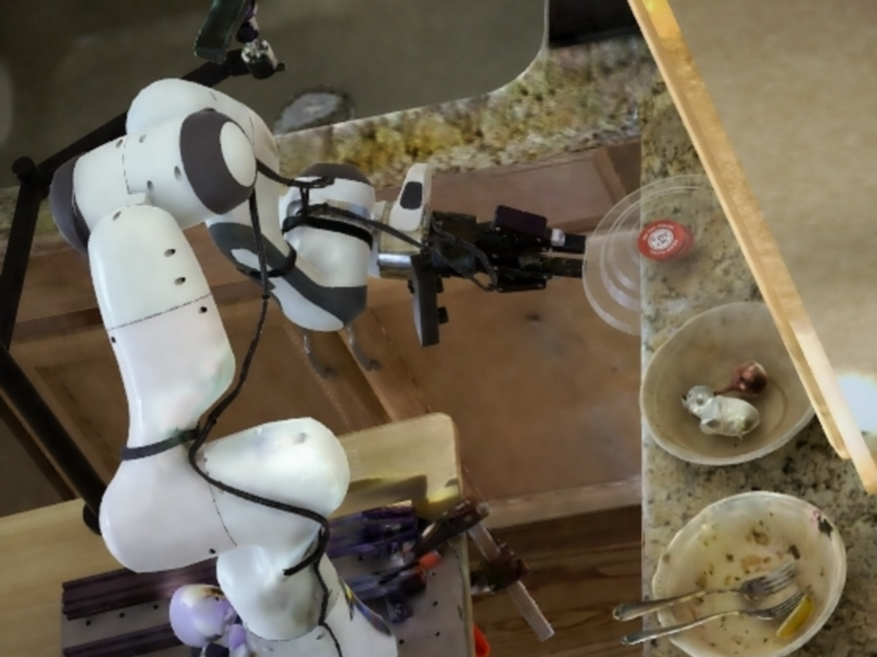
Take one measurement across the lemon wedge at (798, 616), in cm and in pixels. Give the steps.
Actual span ≈ 5.2 cm
Edge pixels: (783, 638), (812, 598)
Span in the image = √((812 − 783)² + (638 − 598)²) = 49 px
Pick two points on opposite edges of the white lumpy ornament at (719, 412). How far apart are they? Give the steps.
Actual span ≈ 4.2 cm
Edge pixels: (711, 434), (725, 397)
Span in the image = √((725 − 711)² + (434 − 397)²) = 40 px
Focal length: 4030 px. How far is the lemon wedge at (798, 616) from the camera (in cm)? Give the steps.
Depth = focal length × actual span ÷ span in the image = 4030 × 5.2 ÷ 49 = 427.7 cm
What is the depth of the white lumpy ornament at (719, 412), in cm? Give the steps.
Depth = focal length × actual span ÷ span in the image = 4030 × 4.2 ÷ 40 = 423.1 cm
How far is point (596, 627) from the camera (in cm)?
534.1
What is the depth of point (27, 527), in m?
4.596
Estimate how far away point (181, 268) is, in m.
3.973
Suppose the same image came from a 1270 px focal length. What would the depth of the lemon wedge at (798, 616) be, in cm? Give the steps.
Depth = focal length × actual span ÷ span in the image = 1270 × 5.2 ÷ 49 = 134.8 cm
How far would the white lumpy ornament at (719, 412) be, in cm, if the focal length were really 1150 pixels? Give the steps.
Depth = focal length × actual span ÷ span in the image = 1150 × 4.2 ÷ 40 = 120.8 cm
